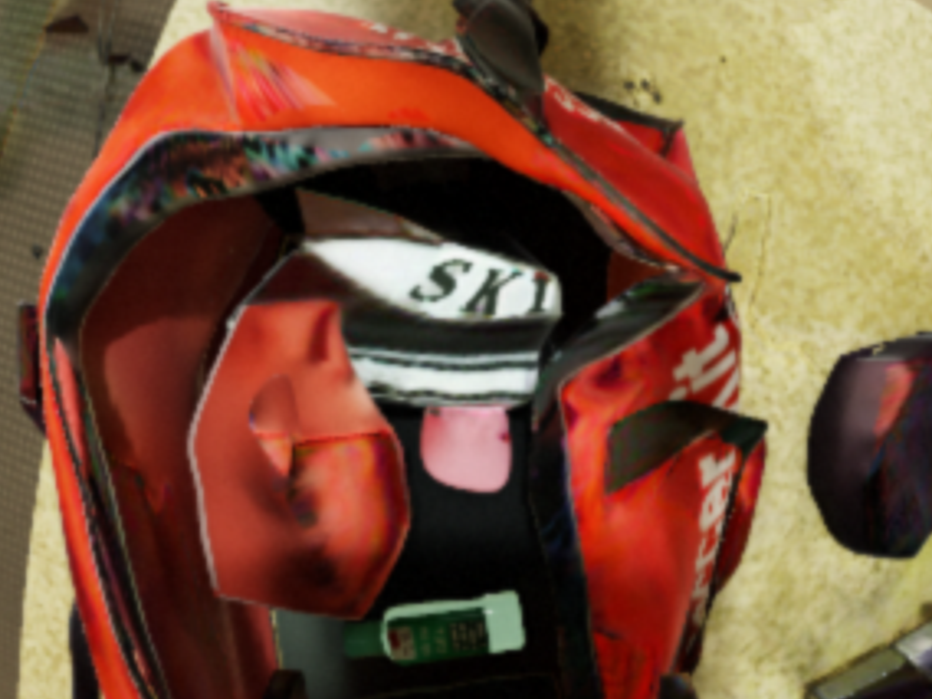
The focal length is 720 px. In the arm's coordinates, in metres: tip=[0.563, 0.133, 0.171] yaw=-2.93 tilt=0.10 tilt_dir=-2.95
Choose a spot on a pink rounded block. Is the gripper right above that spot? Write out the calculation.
Pink rounded block: at (461, 464)
Spot straight below the gripper: (449, 461)
Error right in the picture ≈ 0.004 m
Error up in the picture ≈ 0.013 m
Picture right, in the arm's axes = (cos(yaw), sin(yaw)) = (cos(-2.93), sin(-2.93)) = (-0.978, -0.210)
Picture up, in the arm's axes = (-sin(yaw), cos(yaw)) = (0.210, -0.978)
Move = error right * picture right + error up * picture up = 0.004 * (-0.978, -0.210) + 0.013 * (0.210, -0.978) = (-0.001, -0.014) m
Target = tip + move = (0.563, 0.133) + (-0.001, -0.014) = (0.562, 0.119) m
Distance to move = sqrt((-0.001)^2 + (-0.014)^2) = 0.014 m
Lined up (within 0.02 m)? 0.014 < 0.02, so yes
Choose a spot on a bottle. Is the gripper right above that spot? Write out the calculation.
Bottle: at (477, 621)
Spot straight below the gripper: (449, 461)
Error right in the picture ≈ 0.017 m
Error up in the picture ≈ -0.111 m
Picture right, in the arm's axes = (cos(yaw), sin(yaw)) = (cos(-2.93), sin(-2.93)) = (-0.978, -0.210)
Picture up, in the arm's axes = (-sin(yaw), cos(yaw)) = (0.210, -0.978)
Move = error right * picture right + error up * picture up = 0.017 * (-0.978, -0.210) + (-0.111) * (0.210, -0.978) = (-0.040, 0.105) m
Target = tip + move = (0.563, 0.133) + (-0.040, 0.105) = (0.523, 0.238) m
Distance to move = sqrt((-0.040)^2 + 0.105^2) = 0.112 m
Lined up (within 0.02 m)? 0.112 >= 0.02, so no
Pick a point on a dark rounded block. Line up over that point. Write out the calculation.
Dark rounded block: at (894, 395)
Spot straight below the gripper: (449, 461)
Error right in the picture ≈ 0.283 m
Error up in the picture ≈ 0.031 m
Picture right, in the arm's axes = (cos(yaw), sin(yaw)) = (cos(-2.93), sin(-2.93)) = (-0.978, -0.210)
Picture up, in the arm's axes = (-sin(yaw), cos(yaw)) = (0.210, -0.978)
Move = error right * picture right + error up * picture up = 0.283 * (-0.978, -0.210) + 0.031 * (0.210, -0.978) = (-0.270, -0.090) m
Target = tip + move = (0.563, 0.133) + (-0.270, -0.090) = (0.293, 0.043) m
Distance to move = sqrt((-0.270)^2 + (-0.090)^2) = 0.285 m
Lined up before moving (within 0.02 m)? 0.285 >= 0.02, so no
